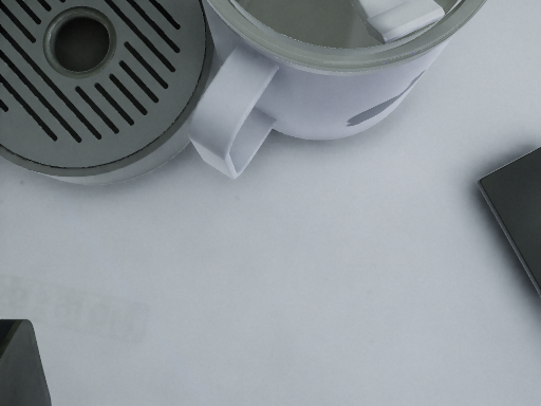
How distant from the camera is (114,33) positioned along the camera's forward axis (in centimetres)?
22.7

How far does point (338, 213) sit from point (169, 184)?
0.07 m

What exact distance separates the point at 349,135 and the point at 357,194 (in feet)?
0.08

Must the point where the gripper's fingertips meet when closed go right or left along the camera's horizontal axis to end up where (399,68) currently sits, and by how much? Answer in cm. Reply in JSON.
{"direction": "right", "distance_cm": 3.0}

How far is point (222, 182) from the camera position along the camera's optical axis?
0.25 meters

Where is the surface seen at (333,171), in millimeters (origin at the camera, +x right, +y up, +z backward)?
(27, 13, -251)

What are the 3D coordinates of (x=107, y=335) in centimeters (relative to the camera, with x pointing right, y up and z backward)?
(-6.9, -5.6, -24.7)

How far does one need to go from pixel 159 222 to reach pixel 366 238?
0.09 meters

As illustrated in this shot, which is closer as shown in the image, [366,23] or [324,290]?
[366,23]

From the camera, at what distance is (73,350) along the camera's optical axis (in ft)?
0.81

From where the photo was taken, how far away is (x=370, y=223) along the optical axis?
0.816 ft

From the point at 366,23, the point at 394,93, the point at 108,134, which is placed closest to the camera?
the point at 366,23

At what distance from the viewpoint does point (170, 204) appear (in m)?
0.25

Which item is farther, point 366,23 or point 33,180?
point 33,180

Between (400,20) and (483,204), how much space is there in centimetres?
12.5

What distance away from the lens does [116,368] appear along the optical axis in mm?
245

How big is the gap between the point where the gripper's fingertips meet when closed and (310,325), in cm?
14.5

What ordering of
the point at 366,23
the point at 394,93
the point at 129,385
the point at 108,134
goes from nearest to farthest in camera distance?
the point at 366,23, the point at 394,93, the point at 108,134, the point at 129,385

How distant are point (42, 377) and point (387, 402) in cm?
18.1

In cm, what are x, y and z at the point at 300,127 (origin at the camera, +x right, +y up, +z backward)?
(1.2, 2.9, -22.5)

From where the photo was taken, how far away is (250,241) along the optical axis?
249 millimetres

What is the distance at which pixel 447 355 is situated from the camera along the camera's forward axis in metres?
0.24

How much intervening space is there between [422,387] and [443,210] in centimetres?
7.5

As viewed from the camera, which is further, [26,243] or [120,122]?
[26,243]

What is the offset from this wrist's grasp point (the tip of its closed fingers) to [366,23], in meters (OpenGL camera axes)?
(0.019, 0.067, -0.049)

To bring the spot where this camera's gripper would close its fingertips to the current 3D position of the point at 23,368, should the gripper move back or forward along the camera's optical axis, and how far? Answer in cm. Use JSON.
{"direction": "back", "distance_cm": 1.9}

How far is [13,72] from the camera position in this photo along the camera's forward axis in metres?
0.23
